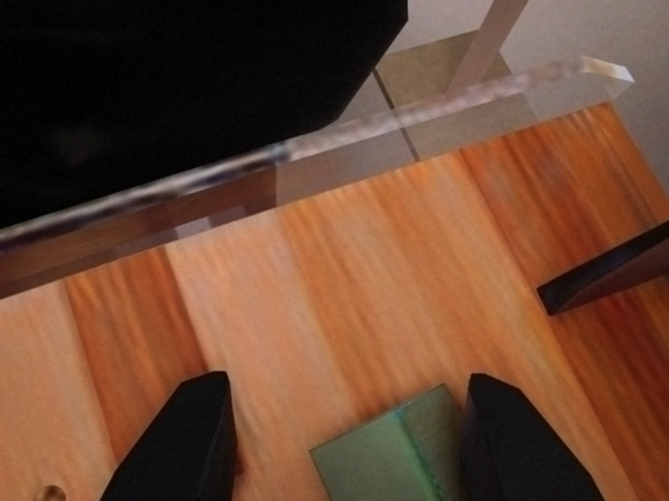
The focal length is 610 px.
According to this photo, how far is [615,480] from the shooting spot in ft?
0.527

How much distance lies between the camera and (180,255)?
0.547ft

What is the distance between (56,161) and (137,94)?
0.060m

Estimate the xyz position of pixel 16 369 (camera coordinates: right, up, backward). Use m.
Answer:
(-0.079, -0.030, -0.152)

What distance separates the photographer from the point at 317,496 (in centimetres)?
15.1

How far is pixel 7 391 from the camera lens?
0.150m

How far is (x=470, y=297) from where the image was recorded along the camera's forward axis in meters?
0.172

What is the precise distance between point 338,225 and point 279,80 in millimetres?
271

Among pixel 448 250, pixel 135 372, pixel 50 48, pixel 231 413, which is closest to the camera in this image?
pixel 231 413

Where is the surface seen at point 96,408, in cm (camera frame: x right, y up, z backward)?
(-5.9, -3.9, -15.1)

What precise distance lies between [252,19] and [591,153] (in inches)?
8.63

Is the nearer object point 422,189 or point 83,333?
point 83,333

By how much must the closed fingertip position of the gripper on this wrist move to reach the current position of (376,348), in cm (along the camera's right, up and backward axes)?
(0.8, 1.0, -2.3)

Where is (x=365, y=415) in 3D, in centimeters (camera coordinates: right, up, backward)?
(0.8, -4.3, -15.9)

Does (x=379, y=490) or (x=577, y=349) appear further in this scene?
(x=577, y=349)

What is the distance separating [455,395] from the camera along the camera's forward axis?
163 mm

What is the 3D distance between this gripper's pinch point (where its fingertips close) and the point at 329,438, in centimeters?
1.9

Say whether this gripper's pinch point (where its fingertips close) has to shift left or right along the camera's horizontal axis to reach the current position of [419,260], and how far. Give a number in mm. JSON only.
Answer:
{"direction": "right", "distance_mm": 21}

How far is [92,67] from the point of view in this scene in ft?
0.987

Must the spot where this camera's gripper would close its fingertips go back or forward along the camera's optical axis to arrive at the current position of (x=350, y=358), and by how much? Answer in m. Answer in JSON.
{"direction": "forward", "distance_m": 0.021}

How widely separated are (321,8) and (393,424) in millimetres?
303

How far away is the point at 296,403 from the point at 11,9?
0.195 m

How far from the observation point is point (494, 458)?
112mm

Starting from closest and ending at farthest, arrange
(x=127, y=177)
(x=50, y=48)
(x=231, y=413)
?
(x=231, y=413), (x=50, y=48), (x=127, y=177)

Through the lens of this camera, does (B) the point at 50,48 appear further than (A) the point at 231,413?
Yes

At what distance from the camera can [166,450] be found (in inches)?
4.42

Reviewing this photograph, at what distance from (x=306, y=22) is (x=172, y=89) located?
0.306ft
